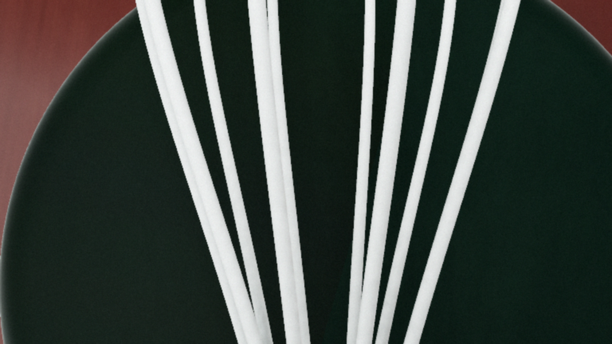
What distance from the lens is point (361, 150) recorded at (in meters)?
0.103

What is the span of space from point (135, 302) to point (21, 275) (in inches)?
1.06

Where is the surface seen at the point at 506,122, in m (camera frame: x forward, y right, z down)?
(0.150, 0.045, -0.011)

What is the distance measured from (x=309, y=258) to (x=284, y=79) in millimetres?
42

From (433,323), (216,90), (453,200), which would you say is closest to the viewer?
(453,200)

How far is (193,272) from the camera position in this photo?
147 millimetres

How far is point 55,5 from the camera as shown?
1.258 ft

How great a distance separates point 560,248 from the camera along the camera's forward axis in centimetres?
14.5

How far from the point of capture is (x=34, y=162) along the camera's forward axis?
6.01 inches

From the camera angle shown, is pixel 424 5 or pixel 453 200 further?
pixel 424 5

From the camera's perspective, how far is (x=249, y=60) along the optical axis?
15.4 centimetres

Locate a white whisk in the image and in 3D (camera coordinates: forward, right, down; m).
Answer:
[223,252], at (0.075, -0.009, 0.009)

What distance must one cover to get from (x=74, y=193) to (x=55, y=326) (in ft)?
0.098

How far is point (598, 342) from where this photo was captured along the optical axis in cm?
14.2

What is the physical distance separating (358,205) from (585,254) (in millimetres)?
70

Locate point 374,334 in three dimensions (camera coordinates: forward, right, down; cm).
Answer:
(14.4, 1.5, 3.5)

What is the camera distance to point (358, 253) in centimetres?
9.8

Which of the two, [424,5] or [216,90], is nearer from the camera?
[216,90]
